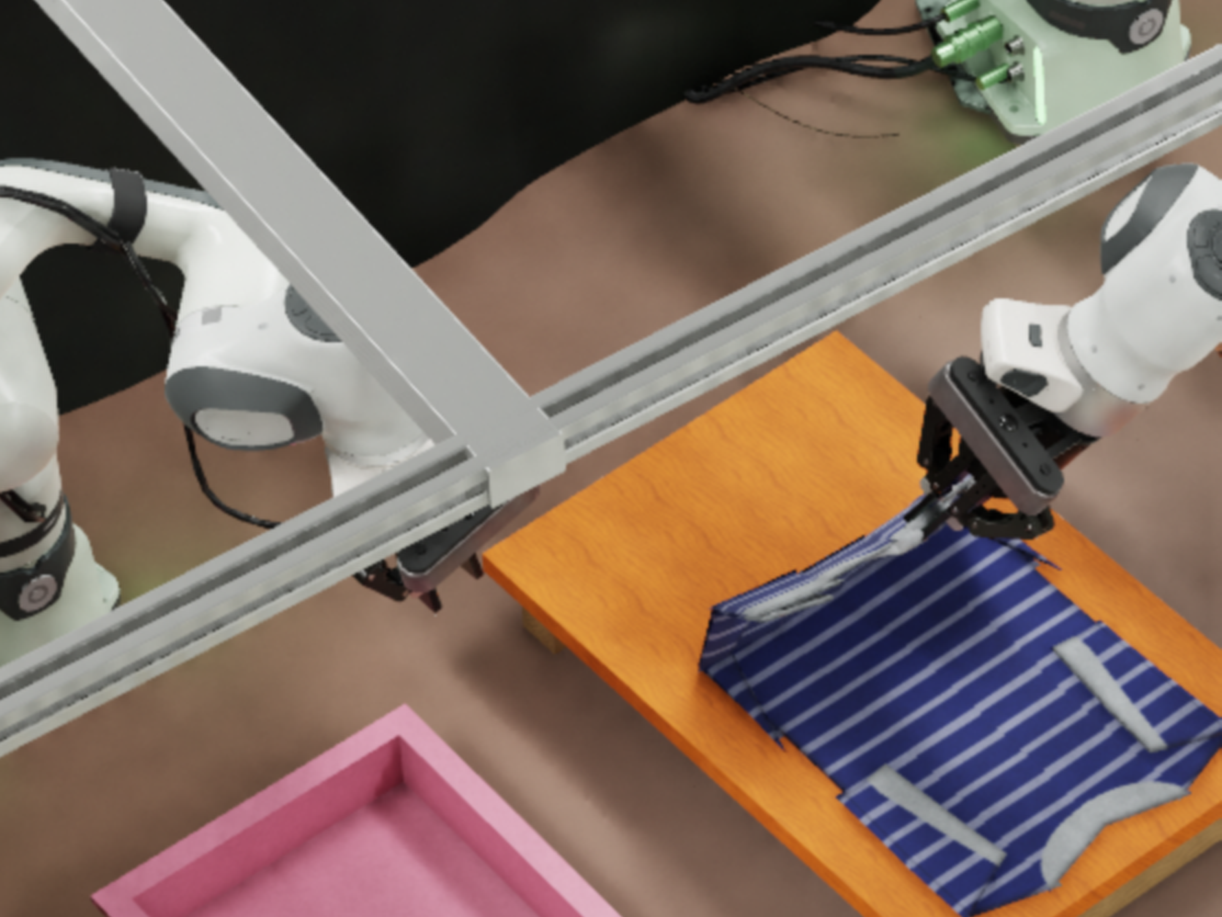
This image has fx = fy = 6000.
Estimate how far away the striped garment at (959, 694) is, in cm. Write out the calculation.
Real size ≈ 28.8 cm
Edges: (819, 559), (1101, 831)
Apparent size = √((1101 - 819)² + (831 - 559)²) = 392 px
Distance from the camera = focal length · real size / apparent size = 6000 · 28.8 / 392 = 440.8 cm
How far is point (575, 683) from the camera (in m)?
4.638
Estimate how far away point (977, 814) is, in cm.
441.3
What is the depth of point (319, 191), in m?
3.302
